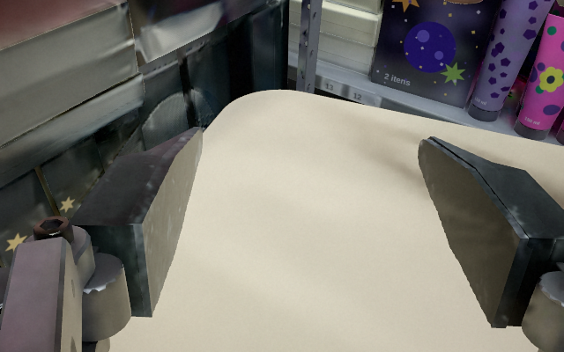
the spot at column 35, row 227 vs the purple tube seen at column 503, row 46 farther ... the purple tube seen at column 503, row 46
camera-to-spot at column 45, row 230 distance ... 69 mm
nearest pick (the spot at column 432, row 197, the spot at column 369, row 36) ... the spot at column 432, row 197
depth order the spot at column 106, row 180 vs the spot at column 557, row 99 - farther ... the spot at column 557, row 99
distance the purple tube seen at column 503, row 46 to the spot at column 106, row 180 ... 722 mm
